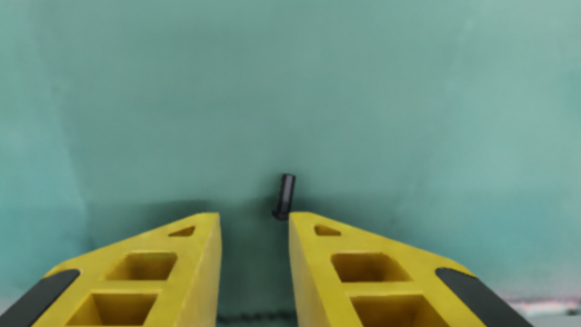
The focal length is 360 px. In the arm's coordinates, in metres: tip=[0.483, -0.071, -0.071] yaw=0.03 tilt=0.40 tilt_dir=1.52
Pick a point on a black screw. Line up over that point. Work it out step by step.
Black screw: at (284, 211)
Going straight down, the gripper lands at: (251, 213)
Gap right in the image ≈ 0.008 m
Gap up in the image ≈ 0.002 m
Image right, in the arm's axes = (cos(yaw), sin(yaw)) = (cos(0.03), sin(0.03)) = (1.000, 0.030)
Image up, in the arm's axes = (-sin(yaw), cos(yaw)) = (-0.030, 1.000)
Move = gap right × image right + gap up × image up = 0.008 × (1.000, 0.030) + 0.002 × (-0.030, 1.000) = (0.008, 0.002) m
Goal = tip + move = (0.483, -0.071) + (0.008, 0.002) = (0.491, -0.069) m
Length of the move = √(0.008² + 0.002²) = 0.008 m
Lined up already (within 0.02 m)? 0.008 < 0.02, so yes
